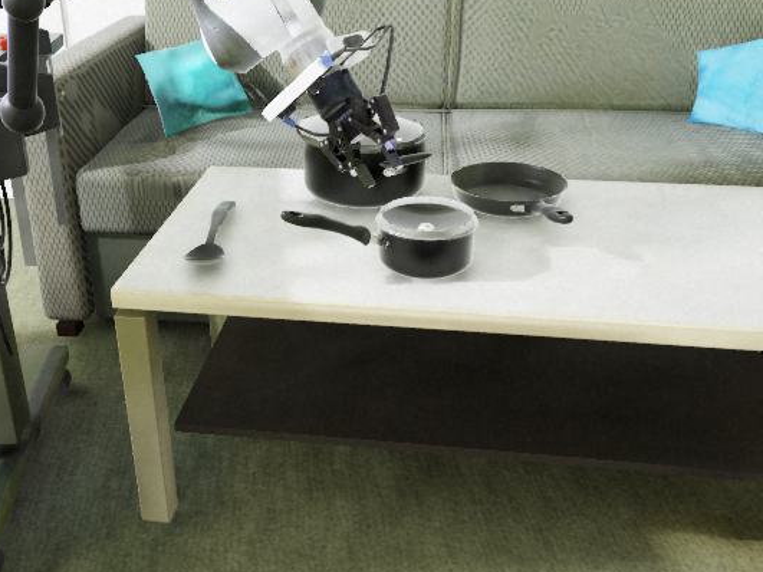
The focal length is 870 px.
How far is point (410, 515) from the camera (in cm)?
148.2
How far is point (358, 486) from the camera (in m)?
1.552
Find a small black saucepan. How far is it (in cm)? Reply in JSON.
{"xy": [450, 250], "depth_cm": 125.2}
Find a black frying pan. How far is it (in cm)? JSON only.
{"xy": [467, 184], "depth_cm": 161.2}
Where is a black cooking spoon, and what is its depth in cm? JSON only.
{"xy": [217, 219], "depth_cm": 143.3}
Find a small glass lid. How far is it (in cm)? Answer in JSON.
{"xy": [440, 213], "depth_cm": 134.5}
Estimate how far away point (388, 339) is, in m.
1.685
